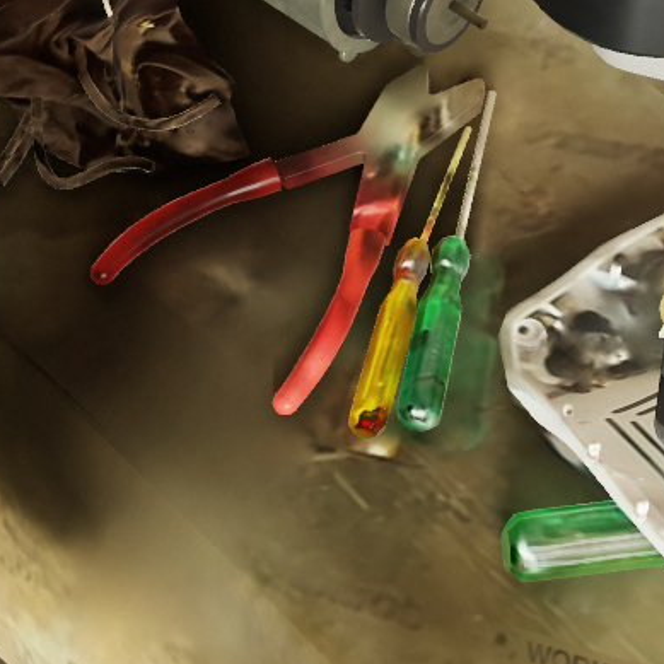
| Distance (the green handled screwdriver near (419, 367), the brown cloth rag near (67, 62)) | 28.1 centimeters. |
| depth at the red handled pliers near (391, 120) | 92.6 centimeters. |
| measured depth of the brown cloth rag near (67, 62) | 96.8 centimeters. |
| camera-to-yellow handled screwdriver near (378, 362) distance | 84.0 centimeters. |
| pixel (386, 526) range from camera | 81.5 centimeters. |
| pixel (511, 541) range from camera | 77.2 centimeters. |
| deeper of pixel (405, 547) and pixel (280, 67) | Pixel (280, 67). |
